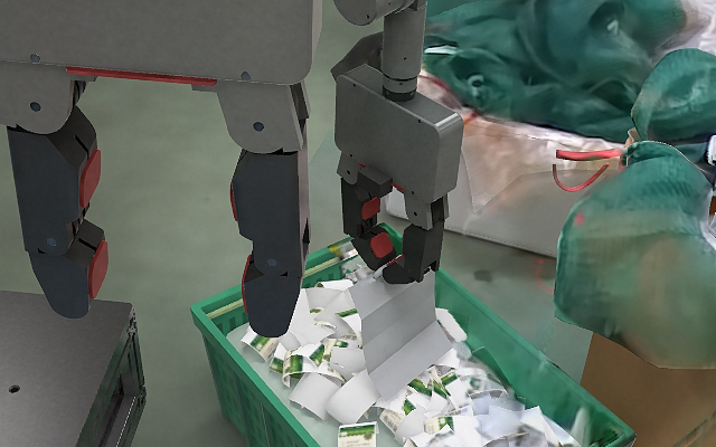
Would the sticker sheet at column 413, row 340 be more than 2 feet from the camera in this shot? Answer in JSON.

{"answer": true}

Please tell me the depth of the point at column 636, row 240 as seen from the camera. Measure in feet. Answer in JSON.

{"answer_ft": 4.1}

The point at column 330, row 255 or the point at column 156, row 7: which one is farther away from the camera? Answer in JSON.

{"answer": "point at column 330, row 255"}

Give me the depth of the point at column 360, row 119. Measure in feet. Answer in JSON.

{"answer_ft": 4.1}

Which of these is closer to the viewer: the point at column 714, row 65 or the point at column 45, row 354? Answer in JSON.

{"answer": "point at column 45, row 354"}

